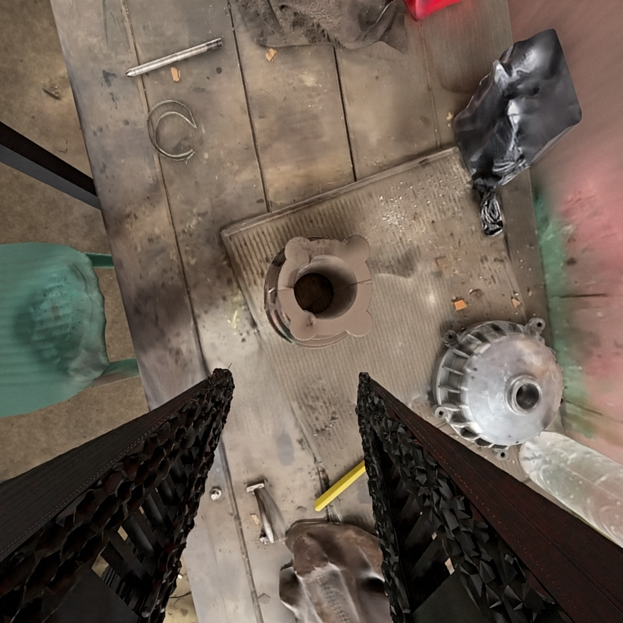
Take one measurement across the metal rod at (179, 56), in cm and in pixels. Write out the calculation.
True size ≈ 13.0 cm
Endpoints: (126, 75), (222, 42)
Apparent size = √((222 − 126)² + (75 − 42)²) = 102 px
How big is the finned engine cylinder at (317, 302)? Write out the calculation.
True size ≈ 12.1 cm
Endpoints: (316, 236), (319, 347)
Apparent size = √((319 − 316)² + (347 − 236)²) = 111 px
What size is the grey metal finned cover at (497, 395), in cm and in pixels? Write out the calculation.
True size ≈ 22.1 cm
Endpoints: (493, 321), (502, 461)
Apparent size = √((502 − 493)² + (461 − 321)²) = 140 px
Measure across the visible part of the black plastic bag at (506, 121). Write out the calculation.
True size ≈ 12.3 cm
Endpoints: (472, 97), (547, 151)
Apparent size = √((547 − 472)² + (151 − 97)²) = 92 px
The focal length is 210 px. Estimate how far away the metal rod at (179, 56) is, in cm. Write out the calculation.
Distance from the camera = focal length × true size ÷ apparent size = 210 × 13.0 ÷ 102 = 26.8 cm
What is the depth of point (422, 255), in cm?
31.5
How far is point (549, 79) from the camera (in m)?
0.223
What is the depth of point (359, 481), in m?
0.320
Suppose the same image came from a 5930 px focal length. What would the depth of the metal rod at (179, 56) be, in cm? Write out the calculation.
Distance from the camera = focal length × true size ÷ apparent size = 5930 × 13.0 ÷ 102 = 755.8 cm
